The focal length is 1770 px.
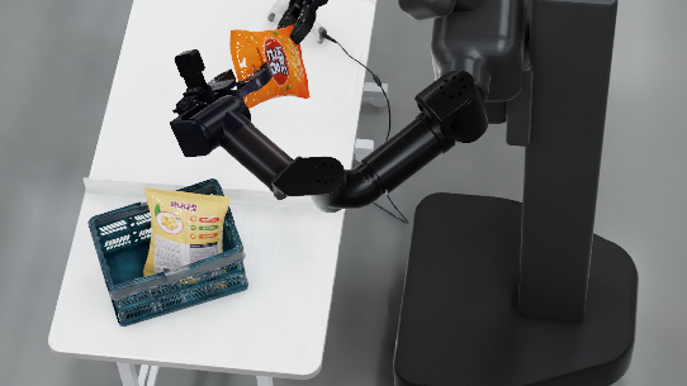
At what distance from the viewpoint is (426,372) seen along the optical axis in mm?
4347

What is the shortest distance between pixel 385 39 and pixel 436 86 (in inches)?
73.81

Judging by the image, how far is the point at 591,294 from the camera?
444.1 centimetres

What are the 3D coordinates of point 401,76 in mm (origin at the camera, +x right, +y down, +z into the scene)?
(169, -342, 5187)

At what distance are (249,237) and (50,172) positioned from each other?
4.001 feet

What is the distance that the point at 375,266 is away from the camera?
4.83m

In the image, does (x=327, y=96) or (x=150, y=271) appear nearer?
(x=150, y=271)

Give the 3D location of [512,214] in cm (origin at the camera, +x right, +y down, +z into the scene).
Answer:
(43.9, 5.6, 458.5)

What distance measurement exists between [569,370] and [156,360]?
108.5 cm

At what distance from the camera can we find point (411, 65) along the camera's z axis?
5209 mm

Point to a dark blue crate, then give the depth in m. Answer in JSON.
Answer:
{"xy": [146, 301], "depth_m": 3.822}

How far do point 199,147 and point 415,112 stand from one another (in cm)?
174.0

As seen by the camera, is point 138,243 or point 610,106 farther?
point 610,106

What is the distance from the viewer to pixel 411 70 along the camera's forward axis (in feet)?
17.06

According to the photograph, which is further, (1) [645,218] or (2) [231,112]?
(1) [645,218]

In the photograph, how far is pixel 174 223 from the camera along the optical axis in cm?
382.7

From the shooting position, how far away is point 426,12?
11.318 ft

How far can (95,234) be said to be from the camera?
382.1 cm
